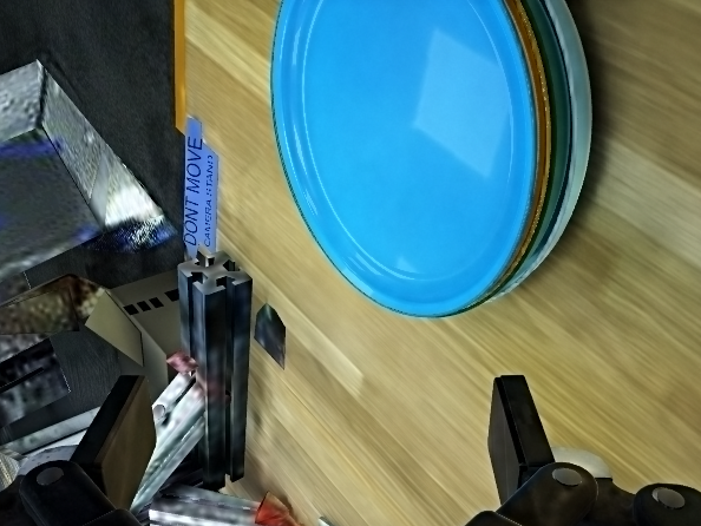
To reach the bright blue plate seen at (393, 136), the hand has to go right.
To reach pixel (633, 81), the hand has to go right.
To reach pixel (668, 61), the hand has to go right.
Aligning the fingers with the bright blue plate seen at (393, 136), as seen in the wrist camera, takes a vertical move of 2.5 centimeters up.
